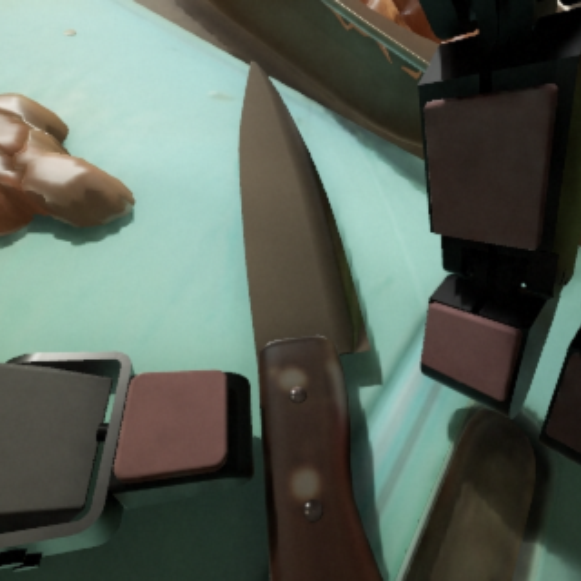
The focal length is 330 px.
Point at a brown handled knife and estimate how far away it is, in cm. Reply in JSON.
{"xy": [298, 400], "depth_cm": 9.1}
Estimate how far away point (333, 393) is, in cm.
9.4
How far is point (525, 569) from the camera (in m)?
0.095
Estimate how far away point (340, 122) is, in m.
0.189
